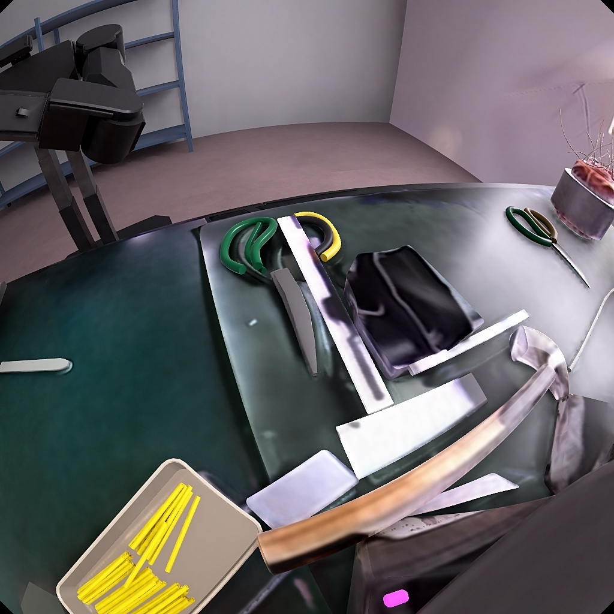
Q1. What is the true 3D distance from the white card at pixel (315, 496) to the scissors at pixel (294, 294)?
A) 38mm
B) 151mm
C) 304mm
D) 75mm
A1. B) 151mm

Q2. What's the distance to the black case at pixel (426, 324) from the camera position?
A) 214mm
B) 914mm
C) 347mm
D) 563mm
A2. A) 214mm

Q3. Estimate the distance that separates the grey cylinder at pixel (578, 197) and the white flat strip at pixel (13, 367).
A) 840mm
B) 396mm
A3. A) 840mm

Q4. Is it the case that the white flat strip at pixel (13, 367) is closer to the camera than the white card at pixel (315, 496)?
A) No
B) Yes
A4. A) No

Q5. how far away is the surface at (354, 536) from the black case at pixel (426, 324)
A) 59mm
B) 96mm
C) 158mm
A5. C) 158mm

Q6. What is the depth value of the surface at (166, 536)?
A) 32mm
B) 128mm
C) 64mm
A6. B) 128mm

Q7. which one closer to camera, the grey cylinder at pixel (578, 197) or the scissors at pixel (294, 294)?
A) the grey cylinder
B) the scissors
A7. B) the scissors

